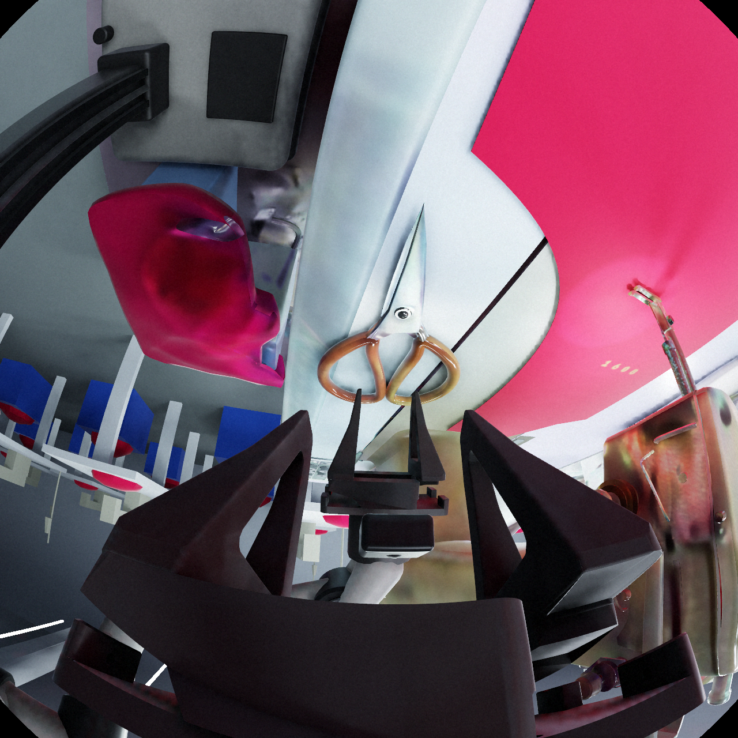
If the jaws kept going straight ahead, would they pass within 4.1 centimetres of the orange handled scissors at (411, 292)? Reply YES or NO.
YES
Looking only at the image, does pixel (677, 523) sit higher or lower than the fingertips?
Lower
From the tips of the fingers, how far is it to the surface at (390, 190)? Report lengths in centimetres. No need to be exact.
About 11 centimetres
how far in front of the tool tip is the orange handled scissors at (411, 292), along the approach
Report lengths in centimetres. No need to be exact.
About 10 centimetres
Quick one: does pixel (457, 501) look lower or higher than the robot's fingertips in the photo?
Lower
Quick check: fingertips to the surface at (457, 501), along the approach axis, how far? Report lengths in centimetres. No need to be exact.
About 17 centimetres
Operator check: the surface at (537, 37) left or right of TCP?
Right
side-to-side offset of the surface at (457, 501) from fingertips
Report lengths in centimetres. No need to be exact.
10 centimetres right
